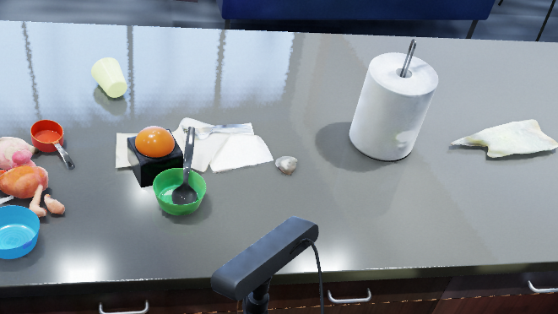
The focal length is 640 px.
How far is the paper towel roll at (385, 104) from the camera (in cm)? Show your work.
Actual size ~ 16.8 cm
Endpoints: (360, 96), (424, 117)
Size in pixels = sqrt((424 - 360)**2 + (117 - 96)**2) = 67 px
Distance from the camera = focal length * actual size / size in pixels = 640 * 16.8 / 67 = 160.5 cm
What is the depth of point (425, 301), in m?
1.588
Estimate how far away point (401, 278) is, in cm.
145.3
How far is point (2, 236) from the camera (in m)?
1.322
